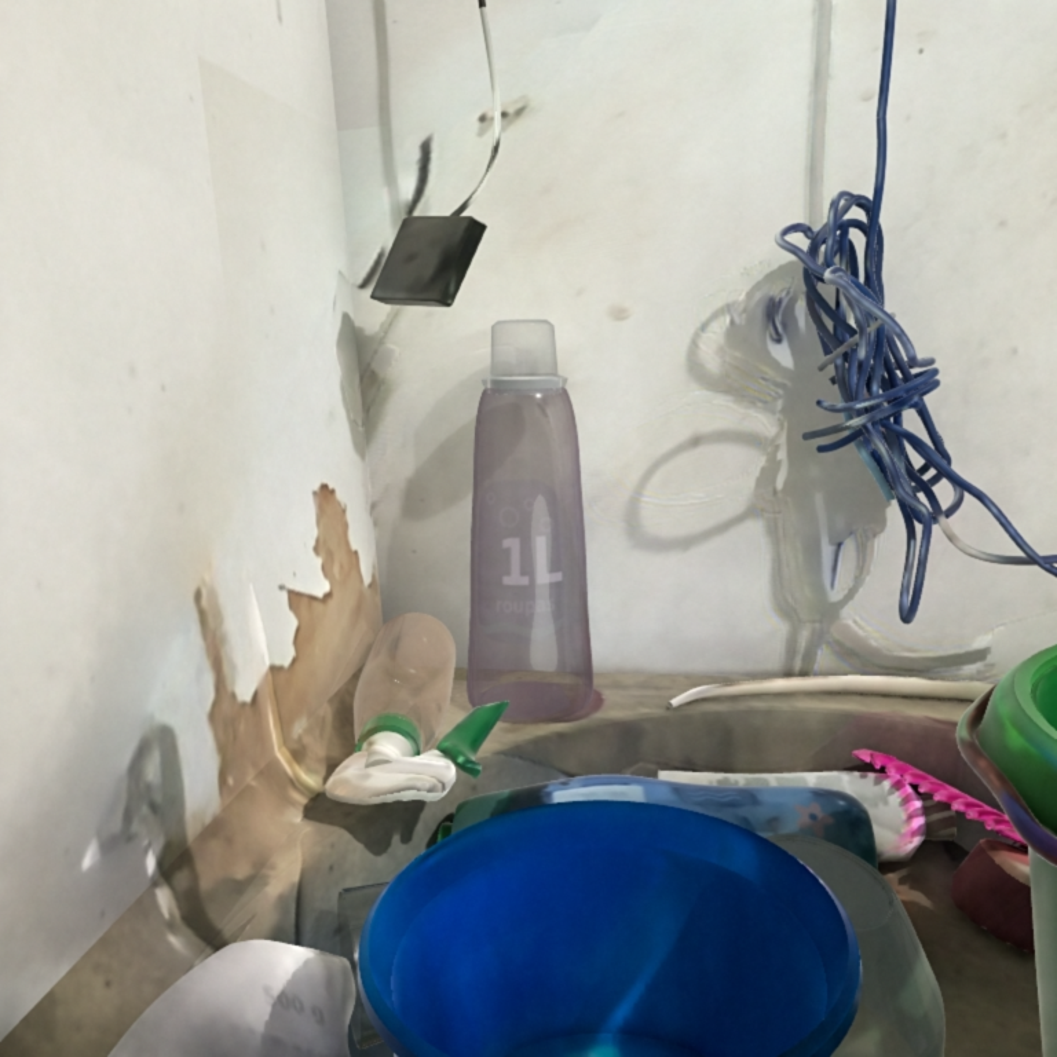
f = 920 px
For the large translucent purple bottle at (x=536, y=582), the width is 0.078 metres.
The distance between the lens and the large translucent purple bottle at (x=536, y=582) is 0.602 metres.
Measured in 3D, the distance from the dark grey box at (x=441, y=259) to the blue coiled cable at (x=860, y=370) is 0.269 metres.
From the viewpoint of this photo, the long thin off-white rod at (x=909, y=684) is 0.618 metres away.
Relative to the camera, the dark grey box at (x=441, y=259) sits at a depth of 0.576 metres.
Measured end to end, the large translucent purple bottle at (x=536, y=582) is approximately 0.219 metres.
